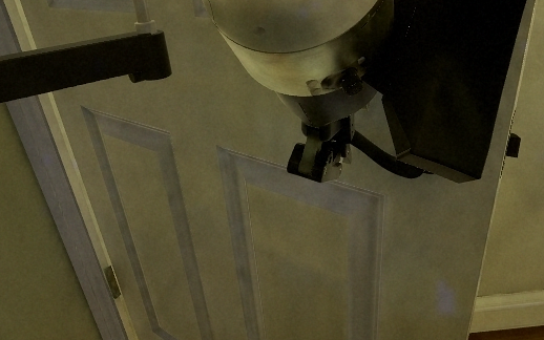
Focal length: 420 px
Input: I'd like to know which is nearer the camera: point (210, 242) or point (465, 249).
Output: point (465, 249)
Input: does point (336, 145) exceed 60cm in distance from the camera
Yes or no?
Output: No.
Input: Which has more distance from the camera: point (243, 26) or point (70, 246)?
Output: Point (70, 246) is more distant.
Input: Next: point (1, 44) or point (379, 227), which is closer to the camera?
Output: I'd say point (379, 227).
